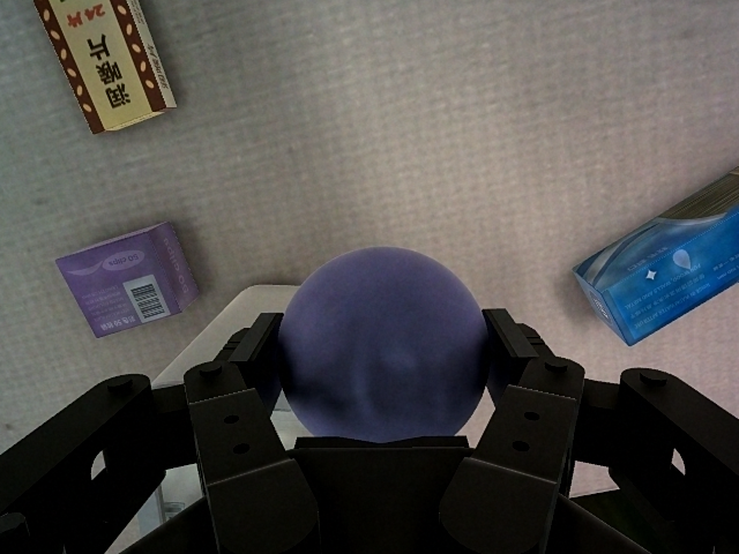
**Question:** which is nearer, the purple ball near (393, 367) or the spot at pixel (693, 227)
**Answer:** the purple ball near (393, 367)

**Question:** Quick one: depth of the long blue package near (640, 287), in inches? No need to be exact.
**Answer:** roughly 12 inches

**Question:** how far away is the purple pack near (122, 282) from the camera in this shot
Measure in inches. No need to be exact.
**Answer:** roughly 14 inches

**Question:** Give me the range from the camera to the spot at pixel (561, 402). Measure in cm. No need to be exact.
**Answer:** roughly 8 centimeters

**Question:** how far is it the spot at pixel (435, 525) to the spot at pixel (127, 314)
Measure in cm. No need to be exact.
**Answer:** roughly 35 centimeters

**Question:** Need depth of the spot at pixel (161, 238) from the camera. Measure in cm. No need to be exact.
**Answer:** roughly 35 centimeters

